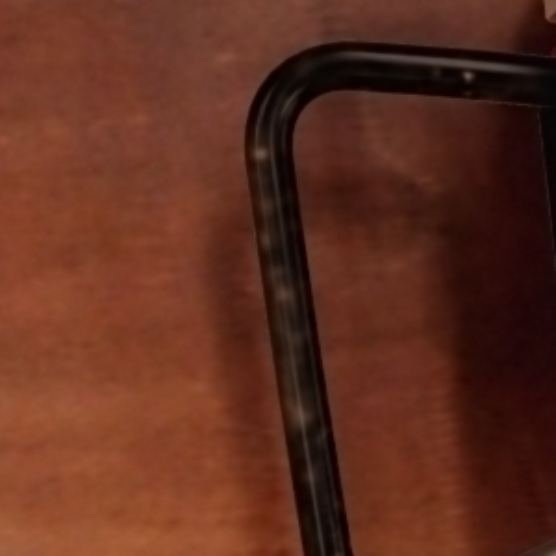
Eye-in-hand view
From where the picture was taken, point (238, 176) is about 252 mm away.
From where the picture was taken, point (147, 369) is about 249 mm away.
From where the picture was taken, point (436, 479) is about 251 mm away.
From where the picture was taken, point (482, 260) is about 254 mm away.
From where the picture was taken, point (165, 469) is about 248 mm away.
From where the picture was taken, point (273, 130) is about 211 mm away.
